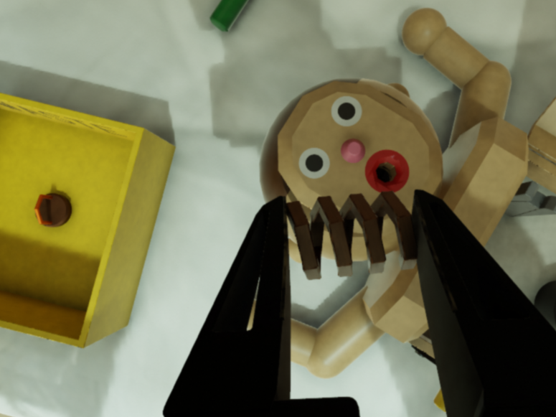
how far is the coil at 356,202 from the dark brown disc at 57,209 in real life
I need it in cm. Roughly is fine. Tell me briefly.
~25 cm

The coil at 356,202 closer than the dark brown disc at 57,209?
Yes.

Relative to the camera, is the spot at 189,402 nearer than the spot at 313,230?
Yes.

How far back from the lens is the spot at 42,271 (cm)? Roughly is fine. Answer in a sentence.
Its depth is about 30 cm.

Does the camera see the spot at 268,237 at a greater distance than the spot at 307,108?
No.

